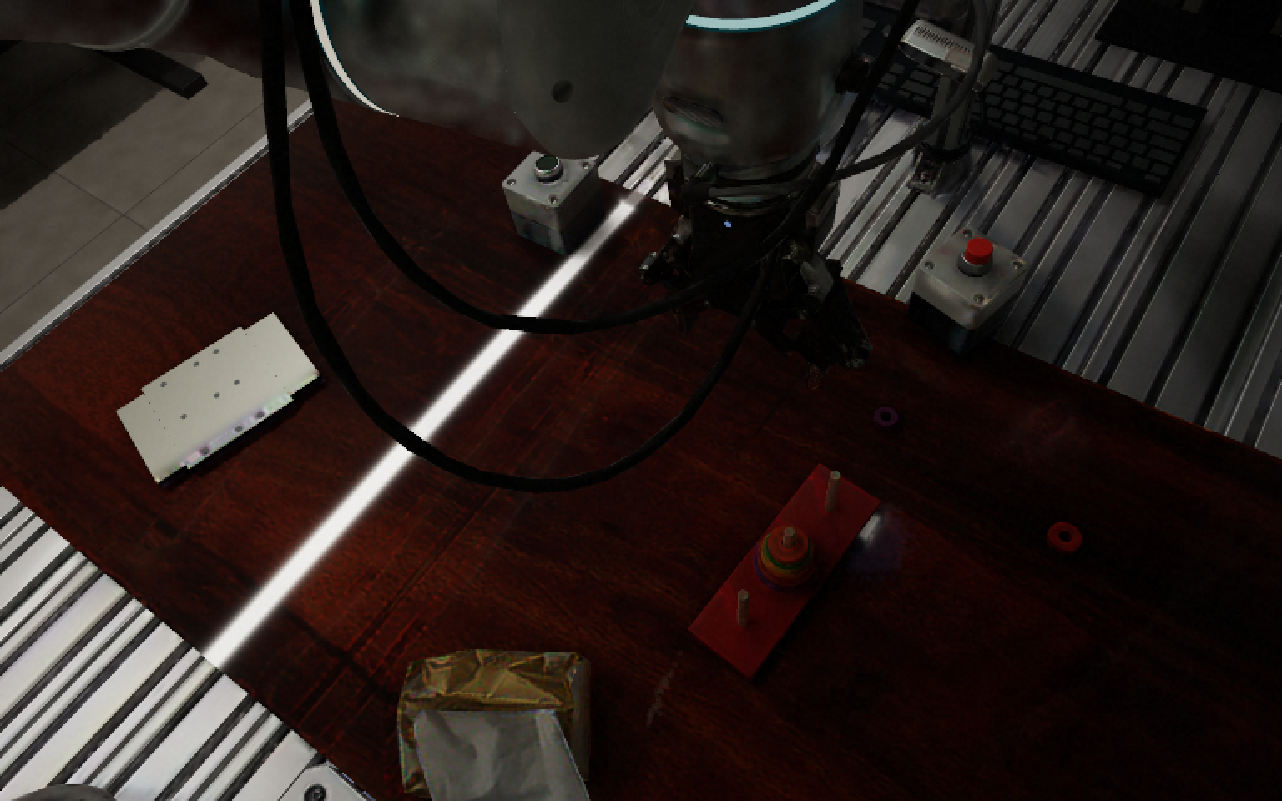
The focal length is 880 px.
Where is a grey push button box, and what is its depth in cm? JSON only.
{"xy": [541, 191], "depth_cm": 86.0}
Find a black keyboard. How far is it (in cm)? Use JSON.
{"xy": [1092, 117], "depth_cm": 91.5}
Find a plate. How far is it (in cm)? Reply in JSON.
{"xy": [187, 431], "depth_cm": 82.5}
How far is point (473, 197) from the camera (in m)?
0.967
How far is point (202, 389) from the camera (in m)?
0.849
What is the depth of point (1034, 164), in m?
0.911
